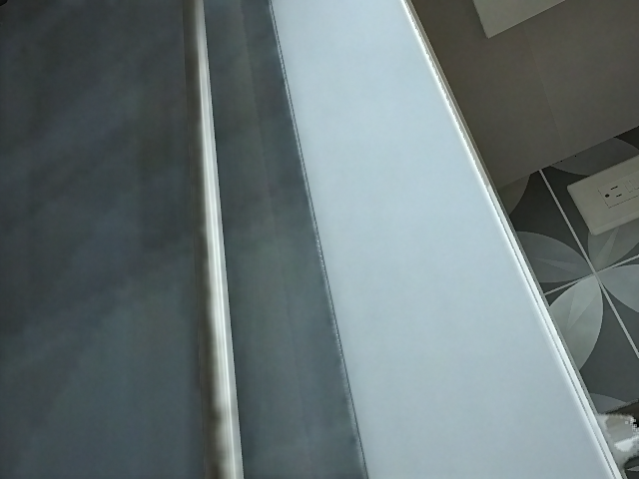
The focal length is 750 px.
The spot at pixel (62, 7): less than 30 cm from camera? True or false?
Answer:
false
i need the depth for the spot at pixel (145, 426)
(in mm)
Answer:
Approximately 302 mm.
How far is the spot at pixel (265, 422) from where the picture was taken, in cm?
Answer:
Looks like 27.7 cm.
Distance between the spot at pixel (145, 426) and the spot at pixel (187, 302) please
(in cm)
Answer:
5.8 cm or so.
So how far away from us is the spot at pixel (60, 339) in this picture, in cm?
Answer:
It's roughly 35.8 cm from the lens.
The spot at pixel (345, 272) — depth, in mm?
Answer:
Depth: 304 mm.
